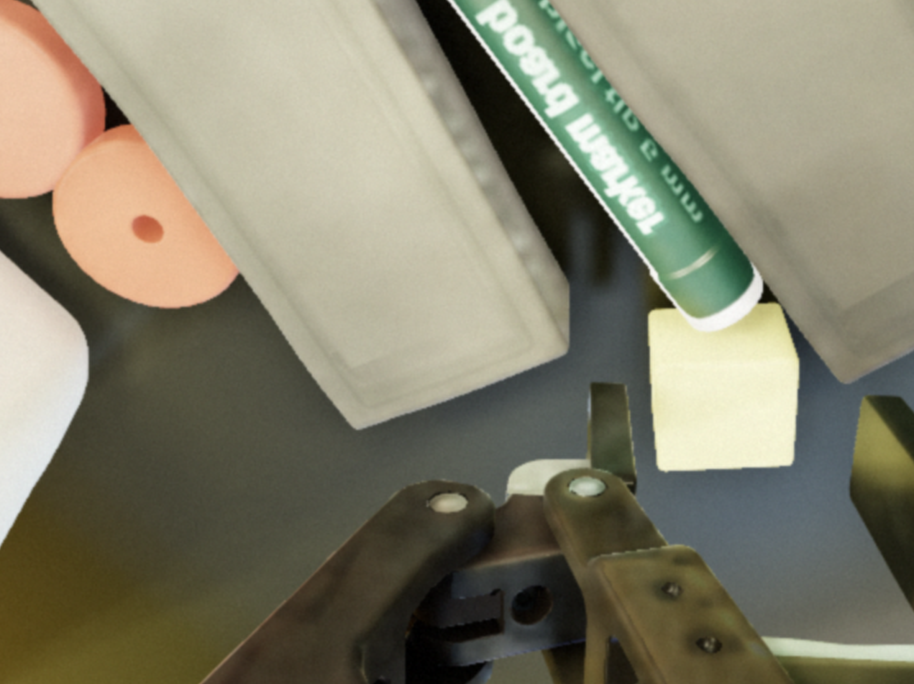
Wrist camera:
> Project the fingertip-to-point (x=863, y=599) vector onto the approach axis: how long is it (cm)? No need to be exact. Tell me briefly.
Approximately 5 cm.
> What two moves in the plane perpendicular to the gripper's axis would put the TCP in line with point (x=535, y=169) (cm)? No need to be exact. Answer in a sentence.
Move 4 cm left and 5 cm up.
> How far does the TCP still need to travel forward to reach the level of point (x=329, y=463) (cm)? No need to be exact. Answer in a sentence.
That'd be 4 cm.
